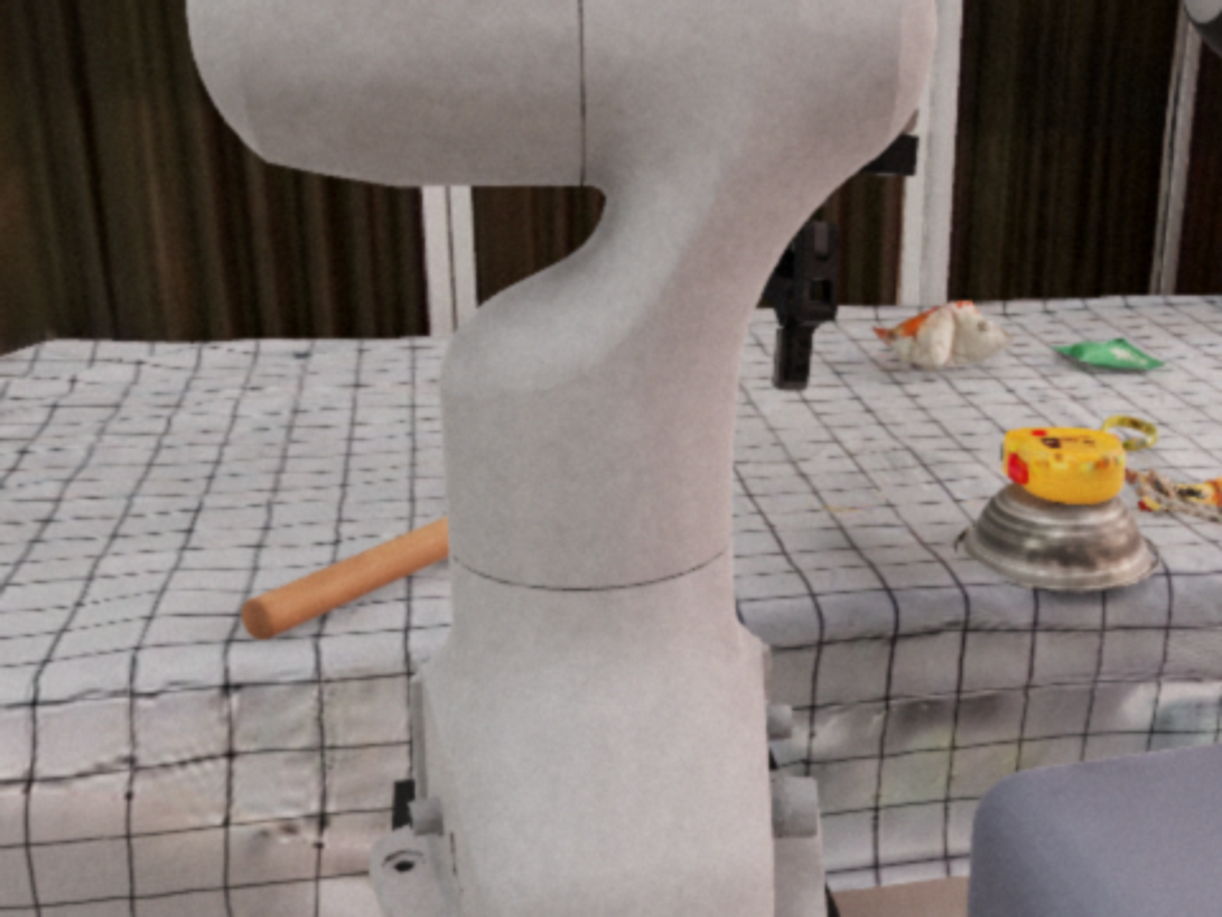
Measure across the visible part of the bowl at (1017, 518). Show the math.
Actual size ≈ 5.5 cm
Edges: (1052, 590), (1063, 504)
Size in the image = √((1063 − 1052)² + (590 − 504)²) = 87 px
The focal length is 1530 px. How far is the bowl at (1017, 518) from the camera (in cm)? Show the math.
Depth = focal length × actual size ÷ size in the image = 1530 × 5.5 ÷ 87 = 96.7 cm
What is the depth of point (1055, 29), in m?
1.742
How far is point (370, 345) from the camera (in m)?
1.471
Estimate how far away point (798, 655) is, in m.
0.910
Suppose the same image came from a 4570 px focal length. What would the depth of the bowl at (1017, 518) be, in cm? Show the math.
Depth = focal length × actual size ÷ size in the image = 4570 × 5.5 ÷ 87 = 288.9 cm
